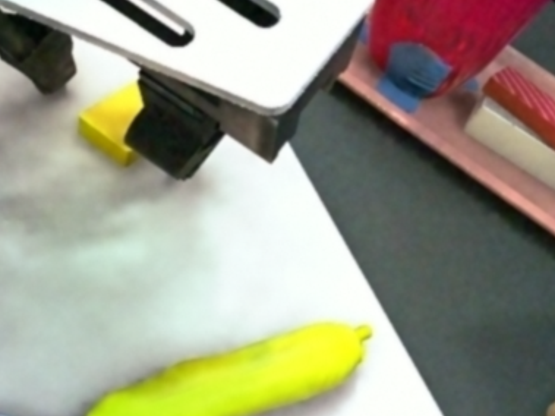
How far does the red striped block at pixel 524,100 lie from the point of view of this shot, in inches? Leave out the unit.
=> 11.8
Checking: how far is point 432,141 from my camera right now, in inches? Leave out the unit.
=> 11.4
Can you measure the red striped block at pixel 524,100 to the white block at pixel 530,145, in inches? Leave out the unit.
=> 1.0
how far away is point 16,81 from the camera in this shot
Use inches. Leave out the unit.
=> 9.4
